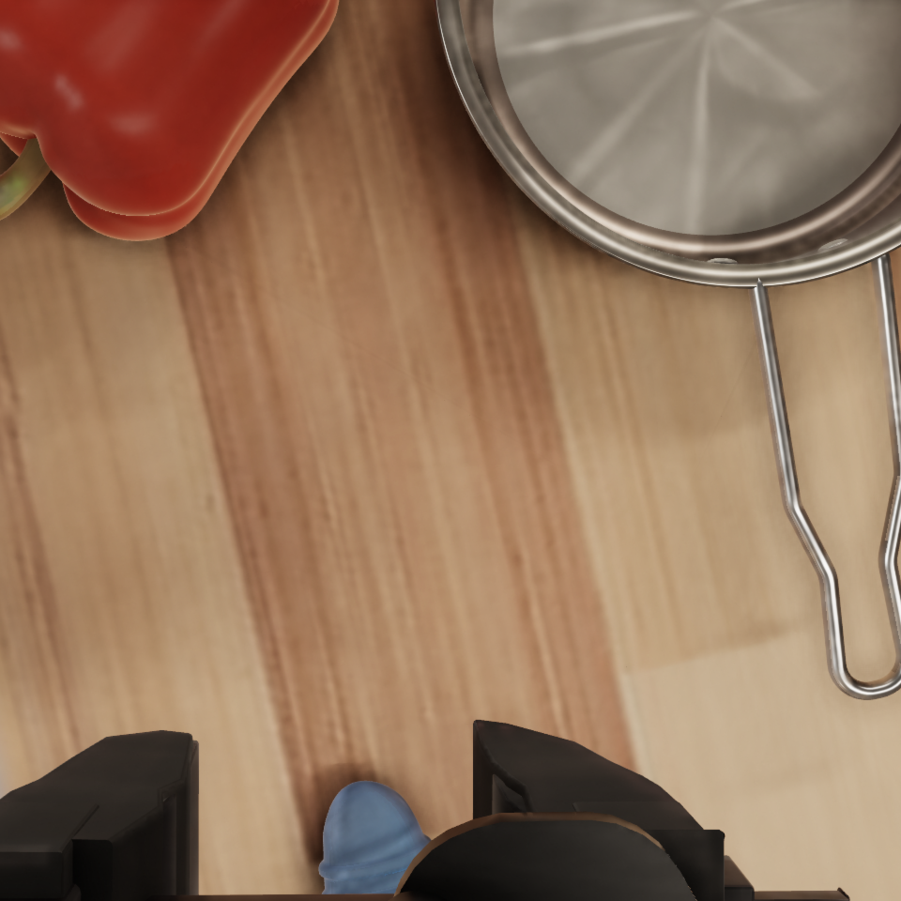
Q1. Is the silver metal pan at [604, 123] less than 25 cm from where the fingers end?
A1. yes

Q2. Is pixel [252, 766] less than 20 cm from where the fingers end?
A2. yes

Q3. Is pixel [136, 441] less than 15 cm from where the fingers end?
A3. yes

